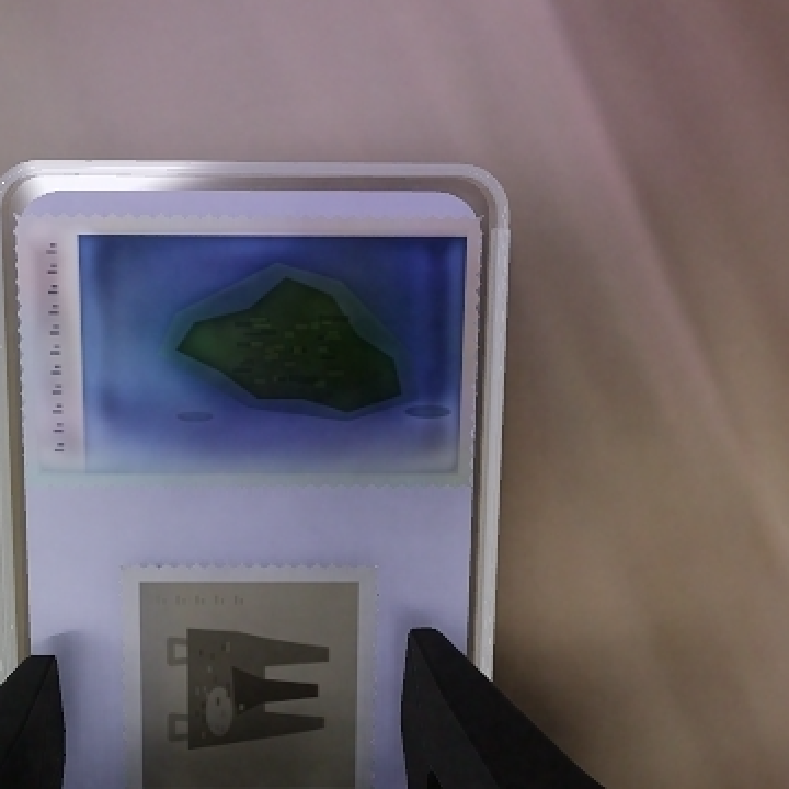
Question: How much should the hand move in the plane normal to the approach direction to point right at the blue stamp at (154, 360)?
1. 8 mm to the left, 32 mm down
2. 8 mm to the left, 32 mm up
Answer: 2

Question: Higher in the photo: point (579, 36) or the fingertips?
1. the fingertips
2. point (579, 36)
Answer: 2

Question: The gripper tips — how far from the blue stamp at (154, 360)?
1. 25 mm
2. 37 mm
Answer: 2

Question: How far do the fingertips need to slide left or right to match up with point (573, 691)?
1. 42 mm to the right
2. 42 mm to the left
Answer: 1

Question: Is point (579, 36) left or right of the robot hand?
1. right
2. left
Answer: 1

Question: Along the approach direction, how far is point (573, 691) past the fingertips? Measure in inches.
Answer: 0.3 in

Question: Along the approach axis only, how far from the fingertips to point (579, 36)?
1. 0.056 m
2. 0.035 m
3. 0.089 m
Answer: 2

